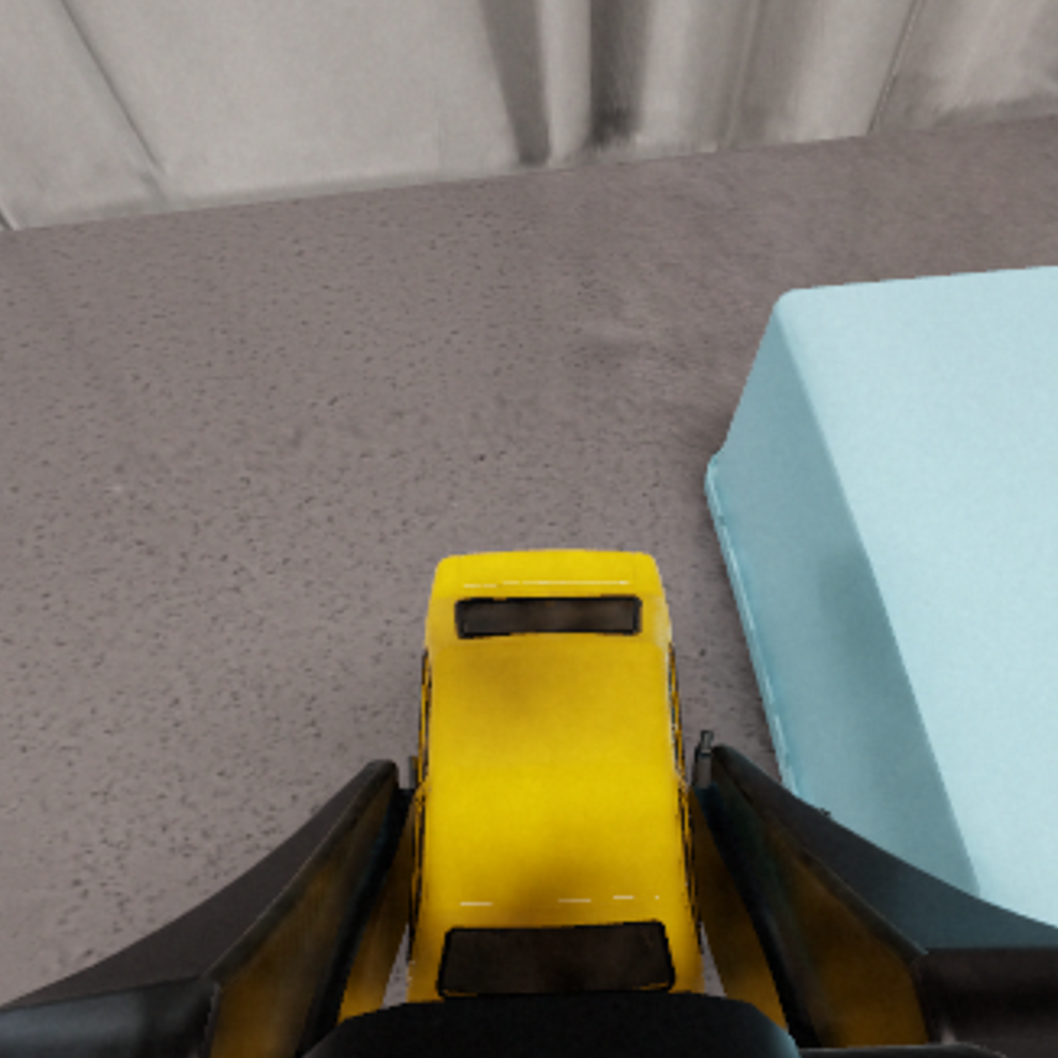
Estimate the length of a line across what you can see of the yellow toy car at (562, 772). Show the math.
True span: about 4.0 cm
Opposite edges: (415, 777), (684, 768)
Span in pixels = sqrt((684 - 415)^2 + (777 - 768)^2) = 269 px
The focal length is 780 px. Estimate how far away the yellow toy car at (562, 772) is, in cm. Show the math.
Distance from the camera = focal length * true span / span in pixels = 780 * 4.0 / 269 = 11.6 cm
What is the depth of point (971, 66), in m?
0.512
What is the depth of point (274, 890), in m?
0.084
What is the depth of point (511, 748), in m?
0.113
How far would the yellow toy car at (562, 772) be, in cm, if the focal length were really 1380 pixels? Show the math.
Distance from the camera = focal length * true span / span in pixels = 1380 * 4.0 / 269 = 20.5 cm
